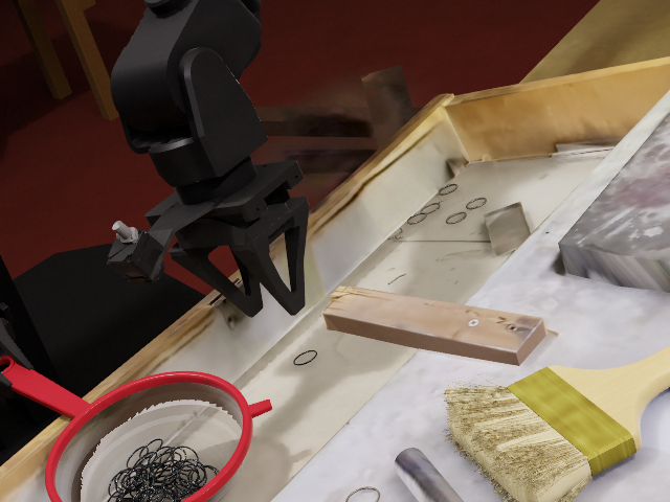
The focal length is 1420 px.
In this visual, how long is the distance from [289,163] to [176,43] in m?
0.114

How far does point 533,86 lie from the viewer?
1178mm

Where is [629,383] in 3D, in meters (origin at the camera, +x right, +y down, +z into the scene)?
(0.136, 0.061, 0.655)

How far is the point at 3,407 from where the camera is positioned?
5.733ft

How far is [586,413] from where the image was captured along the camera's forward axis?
64.3 centimetres

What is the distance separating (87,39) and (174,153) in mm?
2034

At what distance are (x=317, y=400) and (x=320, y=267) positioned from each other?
0.176 m

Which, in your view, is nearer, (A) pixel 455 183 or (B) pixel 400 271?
(B) pixel 400 271

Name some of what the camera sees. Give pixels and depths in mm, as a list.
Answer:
- wooden block (379, 317): 779 mm
- rectangular block (509, 220): 1092 mm
- shiny metal tube (425, 479): 637 mm
- wide flat brush (552, 457): 618 mm

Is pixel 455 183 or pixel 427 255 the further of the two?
pixel 455 183

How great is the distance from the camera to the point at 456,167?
1251 millimetres

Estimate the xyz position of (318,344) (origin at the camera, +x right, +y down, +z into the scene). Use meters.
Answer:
(-0.012, 0.069, 1.052)

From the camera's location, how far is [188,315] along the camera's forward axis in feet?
3.420

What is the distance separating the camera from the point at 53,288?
6.419 ft

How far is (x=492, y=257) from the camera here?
1.064 m

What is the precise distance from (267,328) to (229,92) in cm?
21.4

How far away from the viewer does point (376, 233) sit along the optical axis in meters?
1.174

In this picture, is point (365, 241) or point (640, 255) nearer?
point (640, 255)
